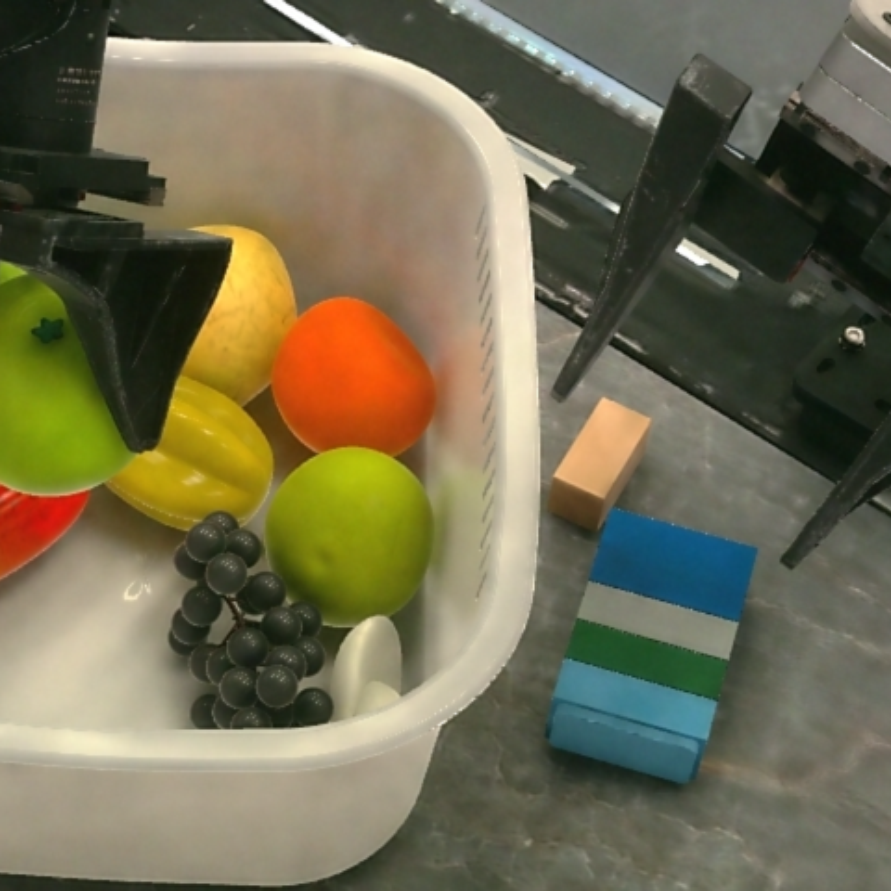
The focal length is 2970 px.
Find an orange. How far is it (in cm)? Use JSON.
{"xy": [379, 401], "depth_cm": 122.1}
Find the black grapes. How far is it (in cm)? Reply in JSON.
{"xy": [203, 548], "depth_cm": 115.3}
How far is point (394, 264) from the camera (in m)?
1.282
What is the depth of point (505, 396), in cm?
111.8
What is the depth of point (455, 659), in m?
1.046
